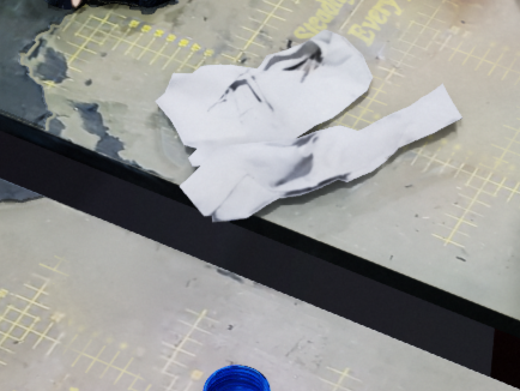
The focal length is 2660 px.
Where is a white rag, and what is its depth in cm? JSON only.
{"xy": [221, 108], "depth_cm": 177.4}
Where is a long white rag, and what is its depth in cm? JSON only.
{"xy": [271, 164], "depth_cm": 174.6}
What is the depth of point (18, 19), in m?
1.857
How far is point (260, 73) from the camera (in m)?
1.808
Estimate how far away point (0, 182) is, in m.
1.747
